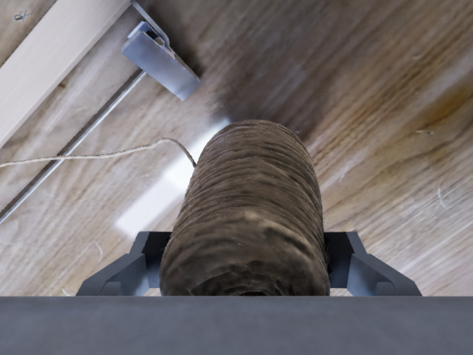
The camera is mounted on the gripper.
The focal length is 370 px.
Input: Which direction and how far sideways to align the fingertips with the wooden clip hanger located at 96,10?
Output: 87 millimetres left
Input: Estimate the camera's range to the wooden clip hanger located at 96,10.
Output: 215 millimetres
